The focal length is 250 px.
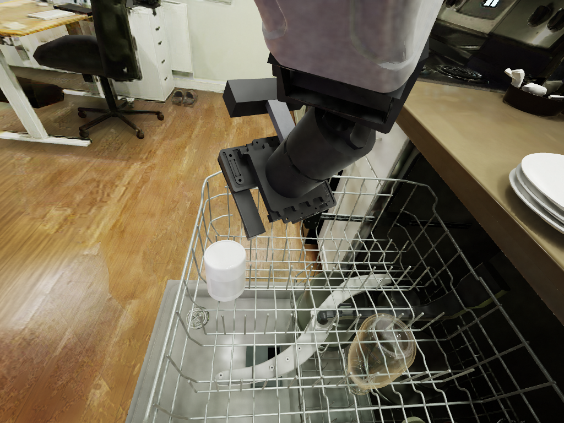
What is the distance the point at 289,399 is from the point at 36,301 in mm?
1083

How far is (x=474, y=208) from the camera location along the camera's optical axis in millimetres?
384

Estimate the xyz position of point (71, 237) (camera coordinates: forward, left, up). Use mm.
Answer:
(1250, 1060, -129)

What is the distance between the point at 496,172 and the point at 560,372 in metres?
0.750

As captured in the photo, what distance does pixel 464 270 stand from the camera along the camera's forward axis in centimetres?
98.6

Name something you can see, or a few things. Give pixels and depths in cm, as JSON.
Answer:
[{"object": "black container", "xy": [526, 95], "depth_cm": 67.5}, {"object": "white mug", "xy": [228, 266], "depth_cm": 45.1}, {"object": "clear glass container", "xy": [379, 359], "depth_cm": 33.4}, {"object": "dishwasher rack", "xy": [490, 283], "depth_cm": 45.0}]

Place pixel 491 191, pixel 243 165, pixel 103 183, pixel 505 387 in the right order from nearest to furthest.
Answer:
pixel 243 165, pixel 491 191, pixel 505 387, pixel 103 183

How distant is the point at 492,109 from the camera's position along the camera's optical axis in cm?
67.1

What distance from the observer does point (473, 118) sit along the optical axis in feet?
1.958

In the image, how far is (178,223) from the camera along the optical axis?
1406 millimetres

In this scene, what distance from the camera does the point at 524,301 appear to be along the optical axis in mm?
815

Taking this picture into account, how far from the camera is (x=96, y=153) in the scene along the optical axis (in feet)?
5.734

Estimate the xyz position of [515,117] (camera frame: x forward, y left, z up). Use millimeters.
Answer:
(650, -611, 247)

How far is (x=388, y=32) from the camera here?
6.6 cm

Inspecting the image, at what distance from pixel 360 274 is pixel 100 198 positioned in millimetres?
1491

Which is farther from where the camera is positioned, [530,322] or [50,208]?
[50,208]

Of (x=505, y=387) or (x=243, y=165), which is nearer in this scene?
(x=243, y=165)

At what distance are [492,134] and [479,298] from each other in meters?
0.345
